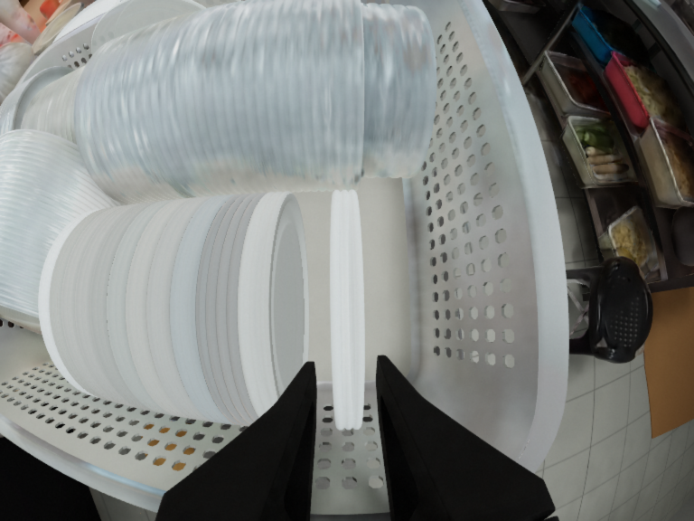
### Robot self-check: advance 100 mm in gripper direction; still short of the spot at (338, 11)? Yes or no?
No

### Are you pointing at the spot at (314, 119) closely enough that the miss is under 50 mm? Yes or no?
No

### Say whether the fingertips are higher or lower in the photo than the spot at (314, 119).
Lower

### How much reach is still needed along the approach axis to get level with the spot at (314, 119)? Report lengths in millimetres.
61

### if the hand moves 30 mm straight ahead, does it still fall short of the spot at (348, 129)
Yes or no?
Yes

